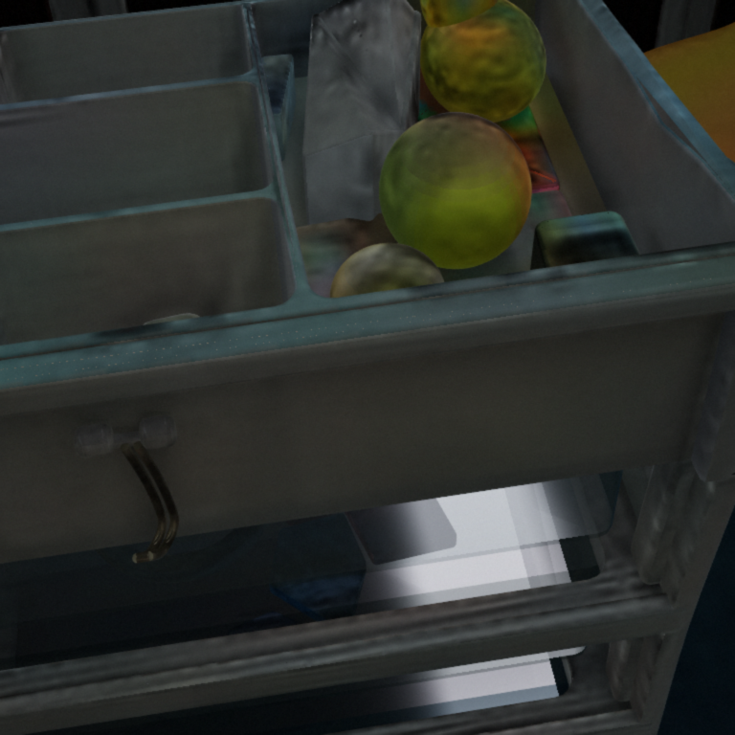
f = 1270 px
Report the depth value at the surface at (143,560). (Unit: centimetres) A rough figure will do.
23 cm.

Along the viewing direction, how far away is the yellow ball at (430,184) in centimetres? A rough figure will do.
27 cm.

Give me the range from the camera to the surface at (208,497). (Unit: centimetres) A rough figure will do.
25 cm.

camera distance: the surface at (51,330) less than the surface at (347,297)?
No.

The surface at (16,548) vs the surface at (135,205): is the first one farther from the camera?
No.

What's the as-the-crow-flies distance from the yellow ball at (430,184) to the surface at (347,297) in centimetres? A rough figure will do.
6 cm.

